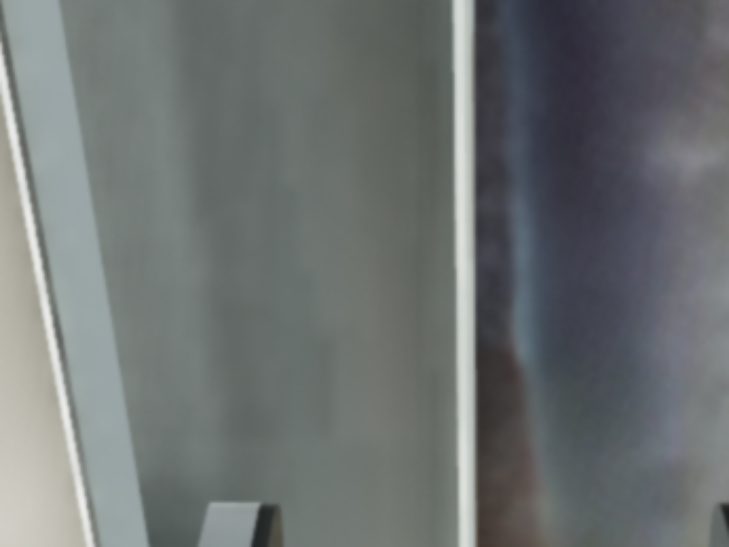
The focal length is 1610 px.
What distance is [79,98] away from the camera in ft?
0.905

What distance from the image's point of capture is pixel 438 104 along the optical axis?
0.880 ft

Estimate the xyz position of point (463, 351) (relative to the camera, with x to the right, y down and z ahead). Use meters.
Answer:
(0.016, 0.012, 0.257)

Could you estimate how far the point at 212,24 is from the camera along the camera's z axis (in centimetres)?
26.6

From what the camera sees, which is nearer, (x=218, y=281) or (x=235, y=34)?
(x=235, y=34)

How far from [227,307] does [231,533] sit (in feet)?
0.457

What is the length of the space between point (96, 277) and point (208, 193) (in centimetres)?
3.7

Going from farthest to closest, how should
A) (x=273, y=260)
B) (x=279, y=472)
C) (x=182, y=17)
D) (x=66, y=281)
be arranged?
1. (x=279, y=472)
2. (x=273, y=260)
3. (x=182, y=17)
4. (x=66, y=281)

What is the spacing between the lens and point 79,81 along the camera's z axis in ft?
0.900

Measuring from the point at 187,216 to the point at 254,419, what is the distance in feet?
0.142

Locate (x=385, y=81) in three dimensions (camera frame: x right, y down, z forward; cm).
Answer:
(0.4, -3.2, 26.7)

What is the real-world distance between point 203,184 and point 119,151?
0.015 m

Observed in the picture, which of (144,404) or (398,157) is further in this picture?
(144,404)

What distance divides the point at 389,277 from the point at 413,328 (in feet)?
0.036

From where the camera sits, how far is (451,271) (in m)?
0.283

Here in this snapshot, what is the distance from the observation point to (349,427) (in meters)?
0.302

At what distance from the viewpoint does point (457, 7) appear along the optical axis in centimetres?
23.0

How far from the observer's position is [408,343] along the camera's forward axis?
292 millimetres

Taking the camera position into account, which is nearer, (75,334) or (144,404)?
(75,334)

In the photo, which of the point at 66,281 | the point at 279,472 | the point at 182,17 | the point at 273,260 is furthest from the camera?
the point at 279,472

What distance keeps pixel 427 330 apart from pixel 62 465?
0.068 meters

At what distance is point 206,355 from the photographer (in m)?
0.298

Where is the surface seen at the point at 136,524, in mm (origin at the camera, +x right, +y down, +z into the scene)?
(-38, 42, 273)
